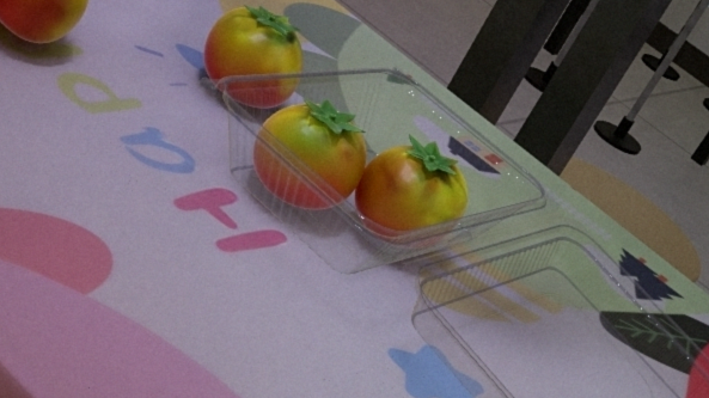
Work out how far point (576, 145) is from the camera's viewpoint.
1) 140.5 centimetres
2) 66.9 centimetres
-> 1
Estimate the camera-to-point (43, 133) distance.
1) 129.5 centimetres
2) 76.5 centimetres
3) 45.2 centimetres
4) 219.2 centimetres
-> 2
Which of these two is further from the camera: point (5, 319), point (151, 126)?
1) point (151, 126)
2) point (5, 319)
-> 1
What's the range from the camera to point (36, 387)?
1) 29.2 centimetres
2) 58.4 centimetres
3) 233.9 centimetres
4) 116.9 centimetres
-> 2
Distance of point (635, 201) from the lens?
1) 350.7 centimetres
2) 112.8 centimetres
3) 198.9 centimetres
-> 3
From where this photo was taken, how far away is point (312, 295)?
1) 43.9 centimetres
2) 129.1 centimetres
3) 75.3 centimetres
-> 3
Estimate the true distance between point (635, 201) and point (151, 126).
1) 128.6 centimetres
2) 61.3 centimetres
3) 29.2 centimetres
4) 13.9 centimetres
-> 1
